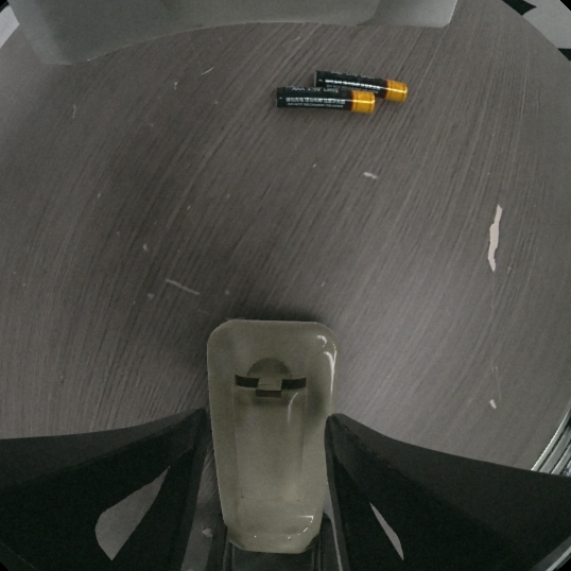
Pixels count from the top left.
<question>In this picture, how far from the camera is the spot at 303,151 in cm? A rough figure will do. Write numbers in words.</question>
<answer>eleven centimetres</answer>
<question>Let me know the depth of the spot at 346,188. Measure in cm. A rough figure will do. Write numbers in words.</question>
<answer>eleven centimetres</answer>
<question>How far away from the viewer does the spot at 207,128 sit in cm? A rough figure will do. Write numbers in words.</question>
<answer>eleven centimetres</answer>
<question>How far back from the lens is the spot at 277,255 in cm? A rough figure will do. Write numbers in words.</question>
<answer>eleven centimetres</answer>
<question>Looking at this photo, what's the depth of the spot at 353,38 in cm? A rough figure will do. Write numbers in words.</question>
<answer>ten centimetres</answer>
